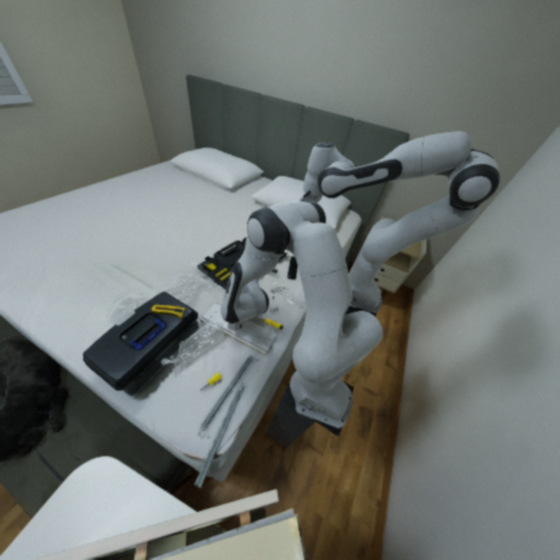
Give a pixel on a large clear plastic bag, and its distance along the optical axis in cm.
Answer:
(195, 345), 90.0 cm

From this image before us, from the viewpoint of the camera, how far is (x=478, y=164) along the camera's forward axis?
1.920 feet

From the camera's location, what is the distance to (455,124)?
4.620 ft

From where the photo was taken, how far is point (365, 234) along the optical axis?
213.5 cm

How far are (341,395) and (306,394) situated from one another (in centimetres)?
11.7

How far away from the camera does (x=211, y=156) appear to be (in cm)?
200.4

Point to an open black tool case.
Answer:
(221, 260)

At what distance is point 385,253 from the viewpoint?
0.811 metres

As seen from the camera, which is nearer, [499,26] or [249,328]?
[249,328]

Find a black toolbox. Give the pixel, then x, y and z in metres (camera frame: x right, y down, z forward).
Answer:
(161, 333), at (-0.444, 0.198, 0.837)

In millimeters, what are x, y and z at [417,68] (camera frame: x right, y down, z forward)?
(826, -1274, 1348)

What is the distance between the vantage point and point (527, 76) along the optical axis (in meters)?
1.175

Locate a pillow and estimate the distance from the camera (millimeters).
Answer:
[229, 171], 1884 millimeters

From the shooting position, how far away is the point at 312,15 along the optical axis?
4.709ft

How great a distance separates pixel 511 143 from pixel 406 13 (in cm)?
96.0

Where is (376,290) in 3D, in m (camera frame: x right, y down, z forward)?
(0.460, 0.049, 1.063)

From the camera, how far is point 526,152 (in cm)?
133.4

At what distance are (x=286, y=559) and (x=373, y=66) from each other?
85.26 inches

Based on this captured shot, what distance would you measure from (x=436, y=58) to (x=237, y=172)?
57.49 inches

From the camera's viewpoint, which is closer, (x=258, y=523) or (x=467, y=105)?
(x=258, y=523)
